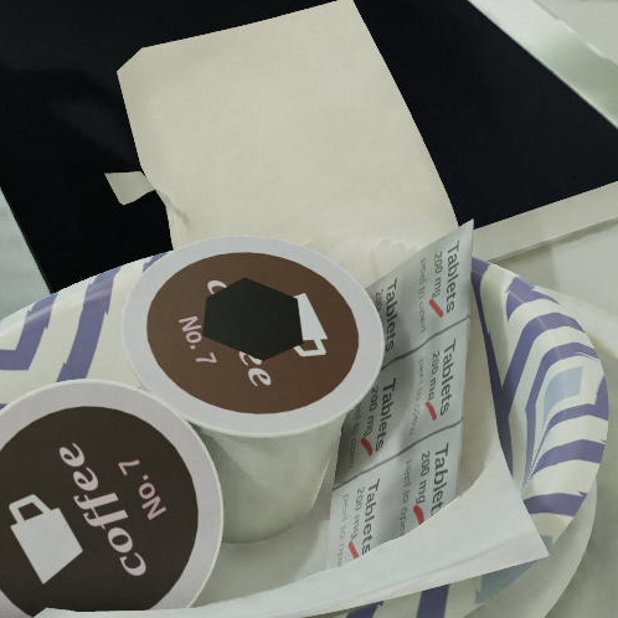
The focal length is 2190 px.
Question: How far does point (305, 76) lie from the point of view of this shot? (in cm) Reply in plain English.
Answer: Depth: 47.7 cm.

Question: Estimate depth: point (8, 431). (in cm) Reply in plain English.
Answer: Approximately 39.3 cm.

Question: Can you estimate how far point (613, 155) is from the coffee pod at (242, 377)? (in cm) Reply in plain English.
Answer: ~20.9 cm

Question: So is point (613, 155) further from the camera than 100 cm, would you say? (yes/no)
Answer: No

Question: Could you estimate how far the coffee pod at (242, 377) is from the camera? (in cm) Reply in plain English.
Answer: It's roughly 40.9 cm from the lens.

Question: Report the depth value at point (418, 72). (in cm) Reply in plain English.
Answer: Estimated at 74.5 cm.

Question: I need the actual distance from point (8, 431) to point (305, 76), not the on-screen one. (in cm) Reply in plain English.
Answer: It comes to 12.3 cm.

